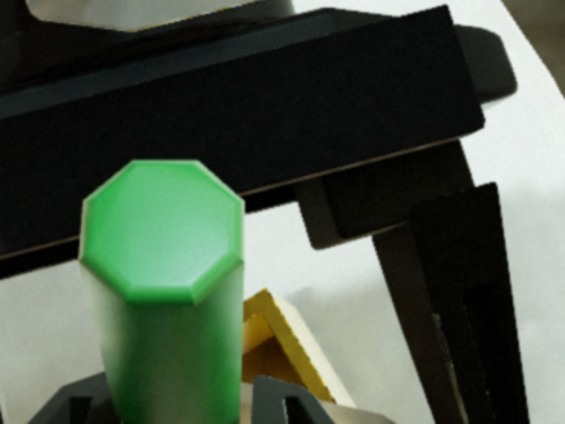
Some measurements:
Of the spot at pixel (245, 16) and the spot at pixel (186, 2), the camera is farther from the spot at pixel (245, 16).
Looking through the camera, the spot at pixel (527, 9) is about 36.1in away.
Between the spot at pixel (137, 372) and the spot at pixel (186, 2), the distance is 1.4in.
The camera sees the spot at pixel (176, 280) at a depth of 3.8in.
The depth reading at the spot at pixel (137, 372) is 4.4in.
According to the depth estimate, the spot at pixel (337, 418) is 8.4in from the camera.
